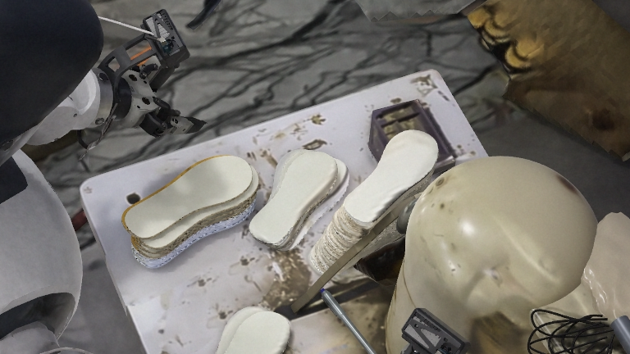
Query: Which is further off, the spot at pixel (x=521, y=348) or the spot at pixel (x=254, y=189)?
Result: the spot at pixel (x=254, y=189)
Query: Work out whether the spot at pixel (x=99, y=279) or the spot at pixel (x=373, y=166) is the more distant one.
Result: the spot at pixel (x=99, y=279)
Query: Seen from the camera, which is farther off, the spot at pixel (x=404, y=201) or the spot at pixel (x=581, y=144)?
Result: the spot at pixel (x=581, y=144)
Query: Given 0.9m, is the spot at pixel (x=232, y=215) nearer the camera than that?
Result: no
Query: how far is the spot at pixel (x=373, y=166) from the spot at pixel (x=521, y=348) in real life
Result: 0.50m
